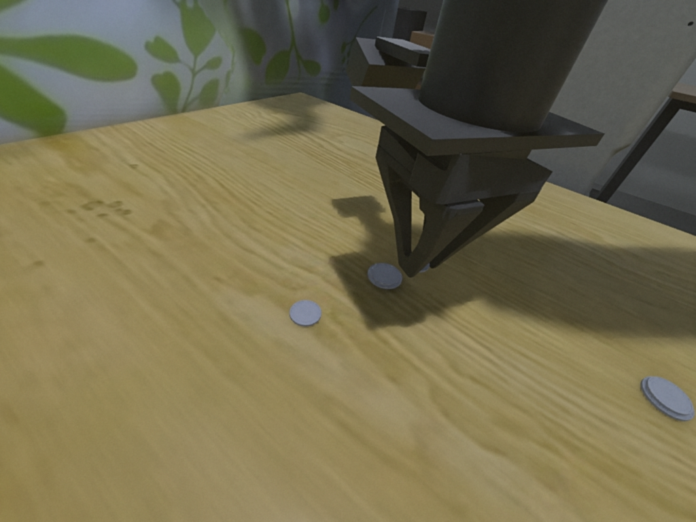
Measured from the camera, the closer of point <395, 258> and point <360, 317> is point <360, 317>.
The round grey disc located at <667, 399> appears at a camera distance of seven inches.
The estimated depth of point <243, 395> from the camera is six inches.
The round grey disc located at <667, 399> lies at a distance from point <138, 42> of about twenty-one inches.
From the viewpoint of this photo, point <134, 312> is seven inches away.
For point <318, 429> versus point <355, 22>, closer to the camera is point <318, 429>.
Point <138, 42> sits thirteen inches from the camera.
Point <355, 22> and point <395, 258> sit about twenty-three inches from each other.
